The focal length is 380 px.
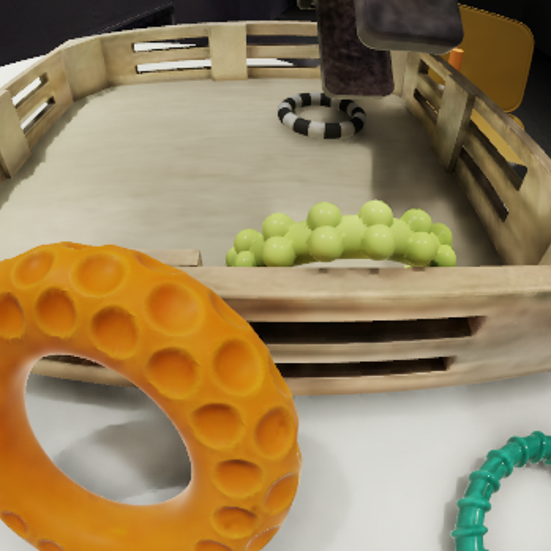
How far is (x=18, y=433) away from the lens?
72mm

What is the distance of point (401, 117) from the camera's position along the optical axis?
25.4cm

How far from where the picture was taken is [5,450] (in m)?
0.067

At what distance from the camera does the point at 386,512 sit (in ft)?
0.314

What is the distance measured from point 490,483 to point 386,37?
11.8cm

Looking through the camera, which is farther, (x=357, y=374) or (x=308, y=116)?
(x=308, y=116)

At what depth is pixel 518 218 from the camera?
14.5cm

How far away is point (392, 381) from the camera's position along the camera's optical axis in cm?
11.4

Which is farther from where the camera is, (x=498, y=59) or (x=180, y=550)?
(x=498, y=59)

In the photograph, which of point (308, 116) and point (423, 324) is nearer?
point (423, 324)

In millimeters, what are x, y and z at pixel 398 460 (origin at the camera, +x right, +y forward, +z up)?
(39, 107, -58)

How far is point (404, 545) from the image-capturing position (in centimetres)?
8.9

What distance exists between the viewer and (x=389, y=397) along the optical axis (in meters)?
0.121

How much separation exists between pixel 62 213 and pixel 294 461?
17.1 centimetres

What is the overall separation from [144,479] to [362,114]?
0.764 ft

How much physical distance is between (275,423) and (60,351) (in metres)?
0.041

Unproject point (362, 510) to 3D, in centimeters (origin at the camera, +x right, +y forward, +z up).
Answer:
(2.7, 9.6, -6.9)
